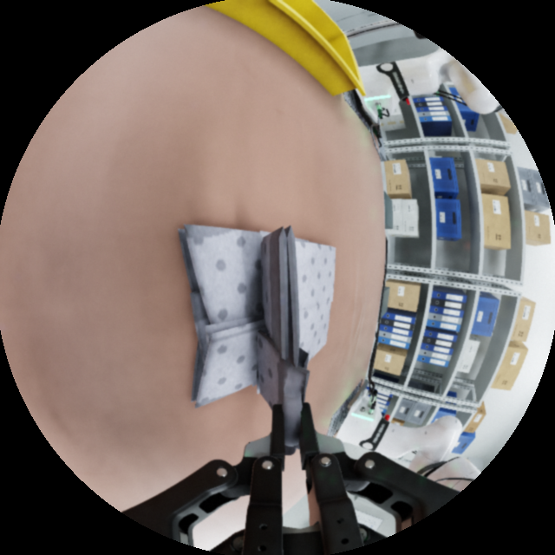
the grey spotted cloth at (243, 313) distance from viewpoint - 15.2 centimetres.
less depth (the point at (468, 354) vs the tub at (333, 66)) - The tub at (333, 66).
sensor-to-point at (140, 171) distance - 9.7 centimetres.
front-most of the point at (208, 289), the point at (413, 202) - The point at (208, 289).
